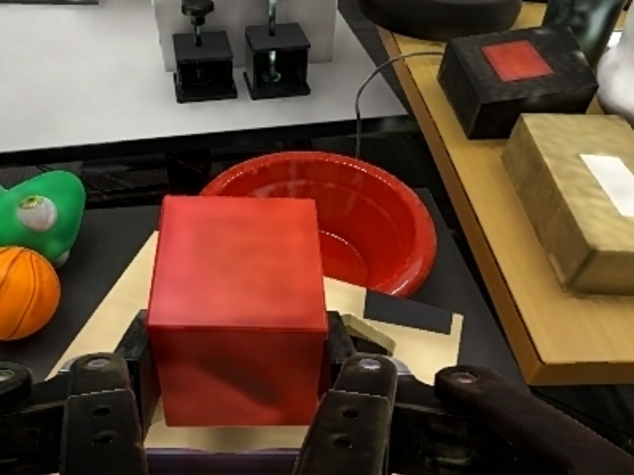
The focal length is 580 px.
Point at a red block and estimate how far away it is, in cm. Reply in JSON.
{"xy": [239, 356], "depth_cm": 14.9}
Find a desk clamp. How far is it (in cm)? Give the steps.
Position in the image: (273, 47)
Edge pixels: (245, 35), (305, 35)
Span in the image = 305 − 245 = 60 px
Actual span ≈ 8.3 cm
Depth = focal length × actual span ÷ span in the image = 580 × 8.3 ÷ 60 = 80.2 cm
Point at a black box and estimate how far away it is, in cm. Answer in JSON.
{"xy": [480, 64], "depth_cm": 54.0}
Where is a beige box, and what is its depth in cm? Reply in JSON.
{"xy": [582, 182], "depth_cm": 41.9}
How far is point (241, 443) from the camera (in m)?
0.20
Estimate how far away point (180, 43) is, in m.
0.80
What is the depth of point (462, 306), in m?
0.42
